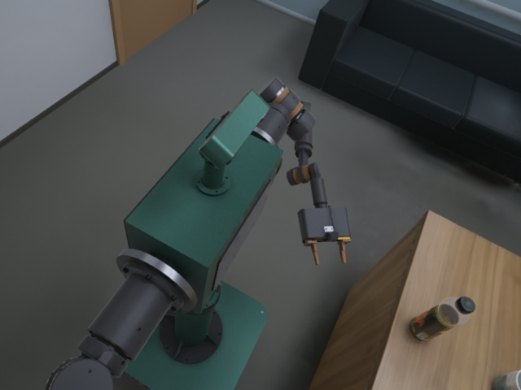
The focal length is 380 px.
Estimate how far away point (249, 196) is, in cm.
72.5
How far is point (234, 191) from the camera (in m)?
0.727
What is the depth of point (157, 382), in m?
1.402
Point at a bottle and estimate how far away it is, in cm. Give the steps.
Position in the image: (449, 317)
Edge pixels: (432, 308), (444, 332)
Size in pixels = sqrt((444 - 432)**2 + (332 - 308)**2) = 27 px
Real size ~ 6.9 cm
Distance = focal length * real size / size in pixels = 380 * 6.9 / 27 = 97.1 cm
